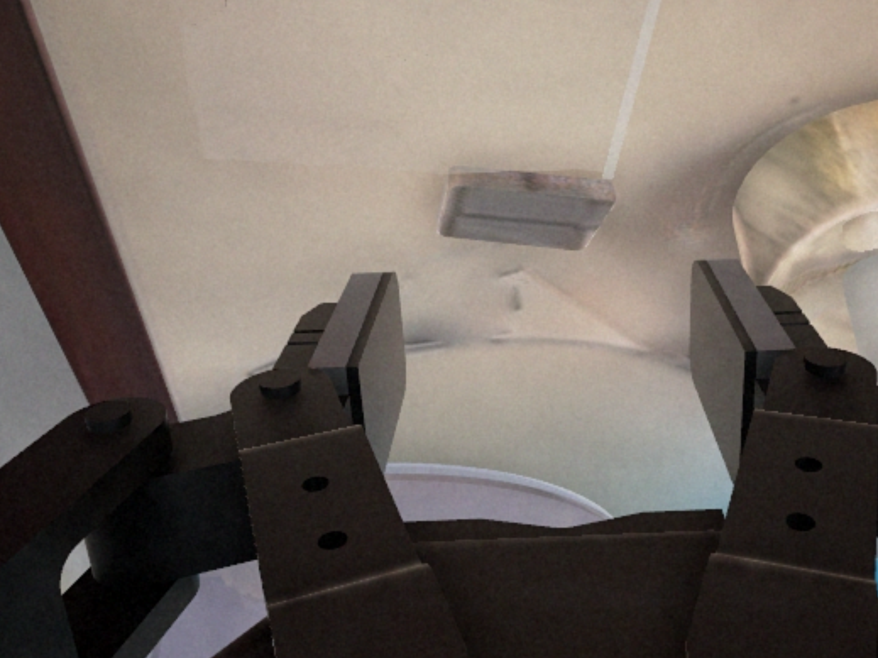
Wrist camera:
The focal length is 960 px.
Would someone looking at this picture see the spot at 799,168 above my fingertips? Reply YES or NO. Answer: YES.
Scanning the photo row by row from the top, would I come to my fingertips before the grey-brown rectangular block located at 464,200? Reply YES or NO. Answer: NO.
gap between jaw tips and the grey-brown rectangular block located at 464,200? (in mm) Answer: Roughly 39 millimetres.
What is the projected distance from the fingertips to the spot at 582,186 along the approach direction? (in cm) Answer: Roughly 3.7 centimetres.
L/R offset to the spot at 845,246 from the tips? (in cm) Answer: 5.3 centimetres to the right.
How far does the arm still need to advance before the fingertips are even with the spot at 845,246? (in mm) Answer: Roughly 16 millimetres.
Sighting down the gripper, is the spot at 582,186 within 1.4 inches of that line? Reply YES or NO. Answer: YES.
